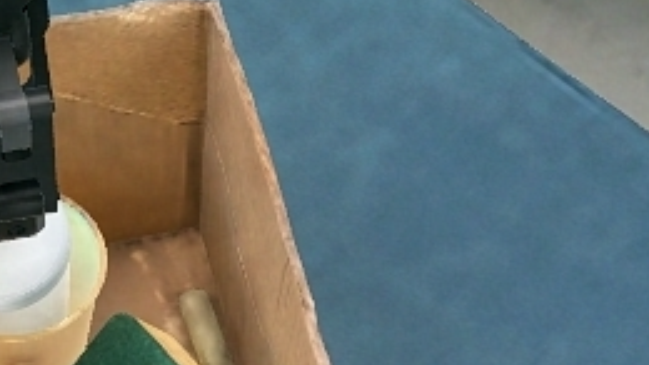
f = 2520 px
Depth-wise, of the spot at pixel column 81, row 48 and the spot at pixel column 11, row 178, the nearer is the spot at pixel column 11, row 178.
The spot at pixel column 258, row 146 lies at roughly 943 millimetres from the camera.
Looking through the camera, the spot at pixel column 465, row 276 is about 1101 millimetres away.
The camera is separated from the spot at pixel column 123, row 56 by 995 millimetres.
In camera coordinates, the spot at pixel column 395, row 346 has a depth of 1079 millimetres.
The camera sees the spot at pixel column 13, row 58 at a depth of 782 millimetres.
